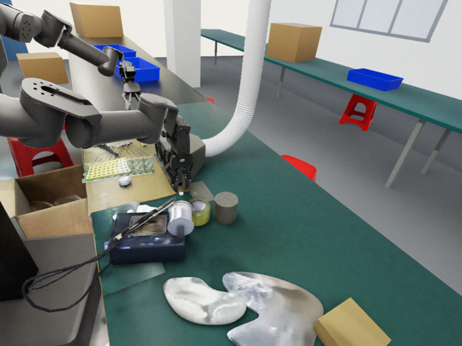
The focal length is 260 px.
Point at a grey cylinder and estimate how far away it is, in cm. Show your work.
Position in the image: (222, 214)
Edges: (225, 224), (226, 191)
Apparent size = sqrt((226 - 225)^2 + (224 - 191)^2) = 33 px
Actual size ≈ 11.0 cm
Distance from the camera = focal length * actual size / apparent size = 260 * 11.0 / 33 = 86.7 cm
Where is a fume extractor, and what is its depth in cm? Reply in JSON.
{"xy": [250, 65], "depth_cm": 101.0}
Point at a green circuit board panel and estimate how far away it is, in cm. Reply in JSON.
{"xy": [117, 175], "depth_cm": 103.6}
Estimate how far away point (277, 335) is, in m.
0.584
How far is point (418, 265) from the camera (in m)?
0.788
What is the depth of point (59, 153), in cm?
197.2
